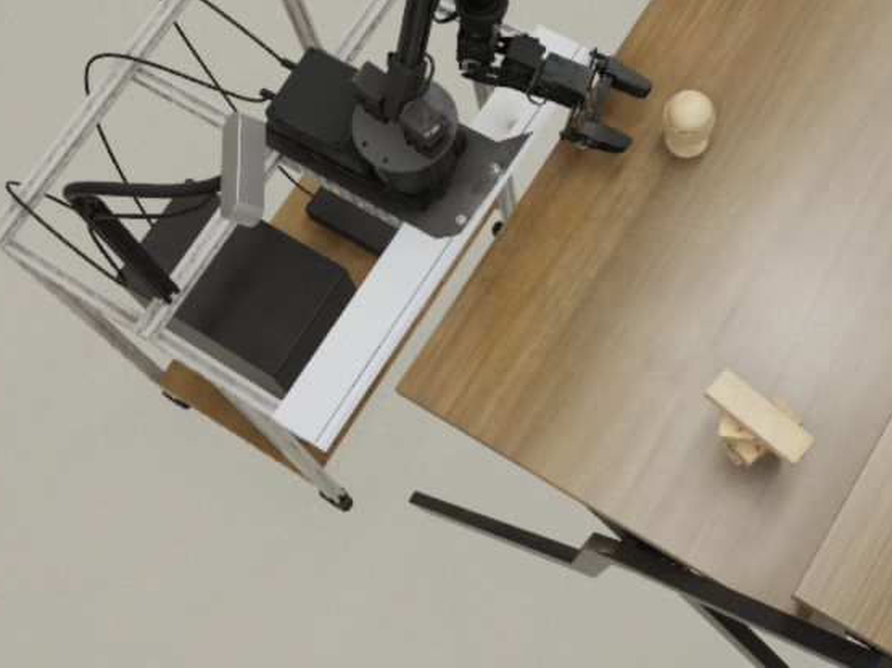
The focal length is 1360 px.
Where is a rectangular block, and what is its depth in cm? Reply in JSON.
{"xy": [739, 395], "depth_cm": 116.4}
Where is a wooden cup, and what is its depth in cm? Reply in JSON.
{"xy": [686, 150], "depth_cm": 133.9}
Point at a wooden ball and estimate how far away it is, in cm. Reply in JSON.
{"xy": [691, 102], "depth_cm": 127.7}
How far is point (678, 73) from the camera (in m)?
1.377
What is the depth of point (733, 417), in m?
1.165
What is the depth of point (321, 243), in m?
1.978
